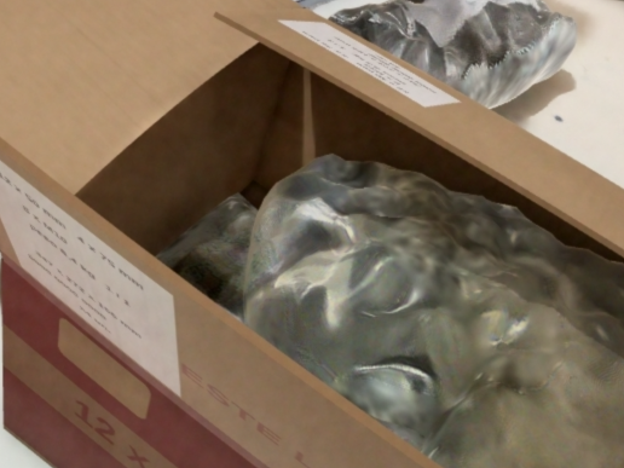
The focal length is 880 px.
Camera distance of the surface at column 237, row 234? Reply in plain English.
I'd say 571 mm.
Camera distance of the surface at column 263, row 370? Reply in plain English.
I'd say 249 mm.
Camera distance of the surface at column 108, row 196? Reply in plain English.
I'd say 461 mm.
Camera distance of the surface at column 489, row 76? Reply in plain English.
I'd say 739 mm.
